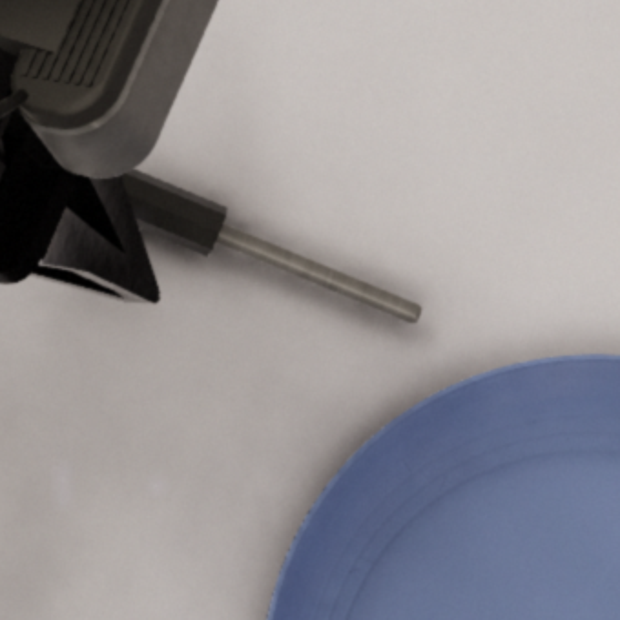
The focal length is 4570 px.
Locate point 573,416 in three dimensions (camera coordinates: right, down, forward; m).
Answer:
(0.070, 0.028, 1.217)

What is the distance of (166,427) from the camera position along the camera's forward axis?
1.203m

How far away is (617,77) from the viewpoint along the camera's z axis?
126.4 centimetres

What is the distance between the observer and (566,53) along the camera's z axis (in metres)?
1.264

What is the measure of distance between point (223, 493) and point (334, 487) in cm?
3.3

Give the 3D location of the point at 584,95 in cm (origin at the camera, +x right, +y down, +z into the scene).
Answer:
(7.6, -5.9, 126.1)

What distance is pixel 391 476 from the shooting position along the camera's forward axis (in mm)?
1198

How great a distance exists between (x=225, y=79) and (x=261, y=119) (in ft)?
0.049

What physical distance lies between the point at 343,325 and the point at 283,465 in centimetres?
4.4

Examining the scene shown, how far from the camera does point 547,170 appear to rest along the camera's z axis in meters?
1.250

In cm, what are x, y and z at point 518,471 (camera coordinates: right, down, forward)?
(5.5, 4.3, 121.3)

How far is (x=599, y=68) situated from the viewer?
4.148 feet

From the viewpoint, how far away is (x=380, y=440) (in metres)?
1.192

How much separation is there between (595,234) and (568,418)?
0.059 meters

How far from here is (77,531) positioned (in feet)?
3.898

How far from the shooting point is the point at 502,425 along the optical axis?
1211mm

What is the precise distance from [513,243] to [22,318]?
13.7 centimetres

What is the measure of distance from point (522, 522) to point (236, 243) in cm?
10.6
